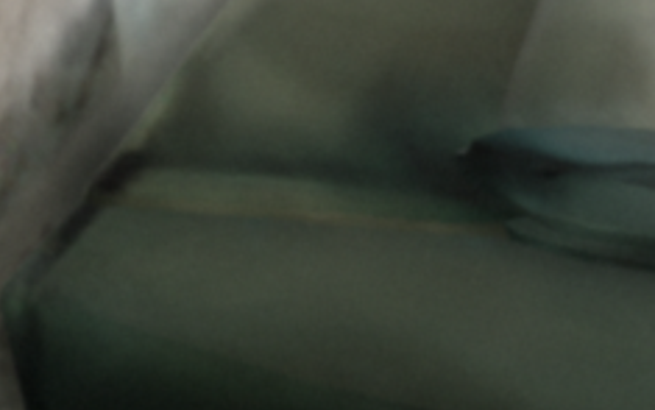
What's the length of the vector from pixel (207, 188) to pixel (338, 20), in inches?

approx 9.7 inches

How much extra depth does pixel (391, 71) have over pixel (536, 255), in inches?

It's 7.4 inches deeper.

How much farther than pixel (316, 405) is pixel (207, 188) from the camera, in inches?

Looks like 5.7 inches.

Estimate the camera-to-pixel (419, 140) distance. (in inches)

Estimated at 31.4 inches.

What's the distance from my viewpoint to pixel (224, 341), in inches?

Roughly 25.9 inches from the viewpoint.

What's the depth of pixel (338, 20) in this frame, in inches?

It's 37.9 inches away.

